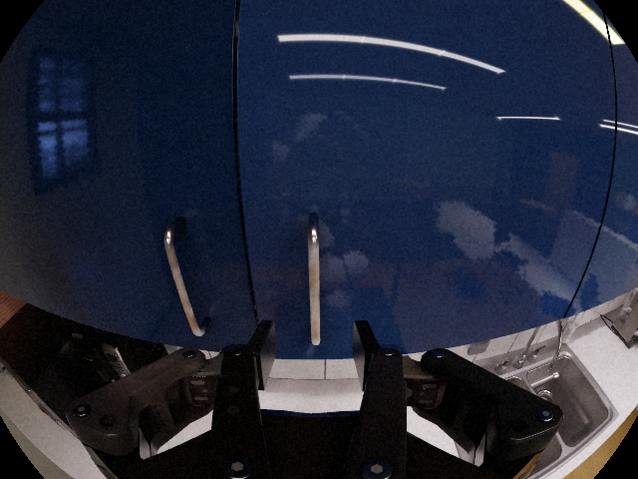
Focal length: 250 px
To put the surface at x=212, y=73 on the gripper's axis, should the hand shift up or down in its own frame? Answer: To aim directly at the surface at x=212, y=73, the end effector must shift, in its own frame, up.
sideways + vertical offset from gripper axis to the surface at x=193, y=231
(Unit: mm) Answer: To center the surface at x=193, y=231 on the tool axis, the gripper moves 98 millimetres to the left and 57 millimetres up.
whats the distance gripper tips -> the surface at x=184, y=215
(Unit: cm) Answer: I estimate 13.6 centimetres.
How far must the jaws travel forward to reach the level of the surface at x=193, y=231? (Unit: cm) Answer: Approx. 5.6 centimetres.
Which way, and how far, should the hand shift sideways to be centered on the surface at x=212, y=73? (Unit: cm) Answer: Estimate: 7.2 centimetres to the left.
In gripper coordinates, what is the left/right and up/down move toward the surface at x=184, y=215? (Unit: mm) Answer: Go 104 millimetres to the left and 70 millimetres up.
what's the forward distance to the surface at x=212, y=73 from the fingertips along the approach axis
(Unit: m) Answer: 0.016 metres forward.
